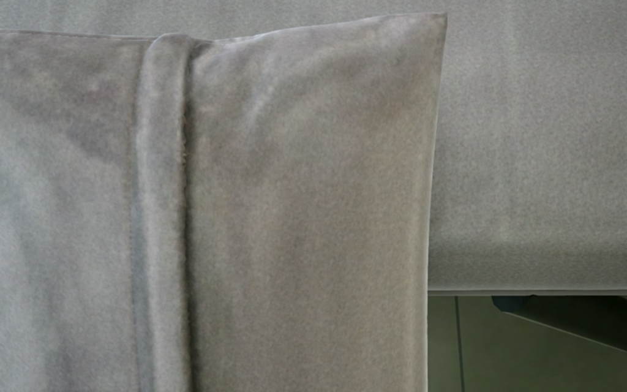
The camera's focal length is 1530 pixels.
Is point (x=130, y=92) or point (x=86, y=13) the nearer one?
Answer: Point (x=130, y=92)
Give the depth of point (x=103, y=183) relative to the camera.
Answer: 0.784 m
Between point (x=22, y=127) and point (x=155, y=24), which is nearer the lens?
Answer: Point (x=22, y=127)
Estimate the distance from the camera to point (x=265, y=352).
Answer: 0.812 m
Depth to point (x=345, y=179), please.
Answer: 0.796 m
